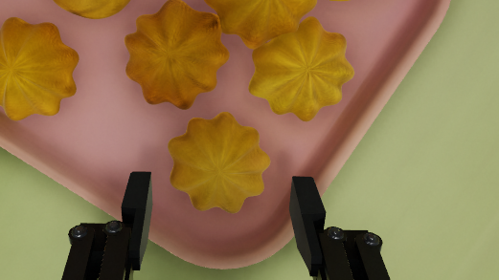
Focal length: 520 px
Prompt: need width of the brown star cookie at pixel (188, 46)
(in mm) Leave out the unit.
Response: 40

Prompt: Kindly provide the distance between the star cookie at pixel (17, 71) and the brown star cookie at pixel (188, 46). (in mm) Leave out the unit.
Response: 67

Prompt: What's the z-distance of the star cookie at pixel (17, 71) from the camera, in mm? Leave out the unit.
Response: 201

Prompt: At what distance from the camera does the brown star cookie at pixel (188, 46) appear, in mm? Leave out the unit.
Response: 201

